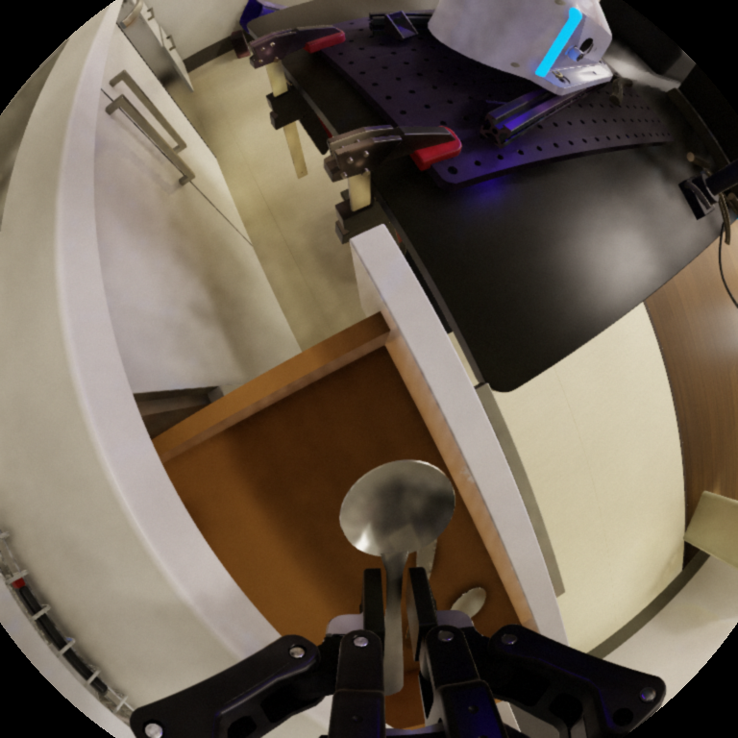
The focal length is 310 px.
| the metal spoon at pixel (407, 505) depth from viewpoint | 4.3 inches |
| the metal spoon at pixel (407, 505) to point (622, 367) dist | 50.2 inches |
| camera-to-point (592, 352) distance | 36.6 inches |
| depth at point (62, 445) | 3.8 inches |
